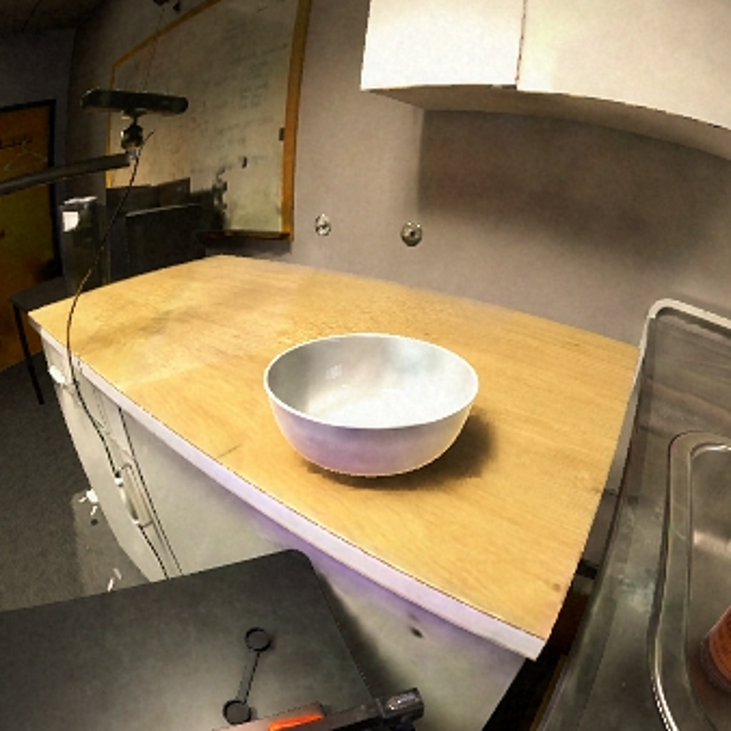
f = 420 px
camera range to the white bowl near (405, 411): 0.404 meters
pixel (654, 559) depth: 0.237 meters
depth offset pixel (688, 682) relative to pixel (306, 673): -0.105 meters
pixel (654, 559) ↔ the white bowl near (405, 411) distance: 0.258 meters
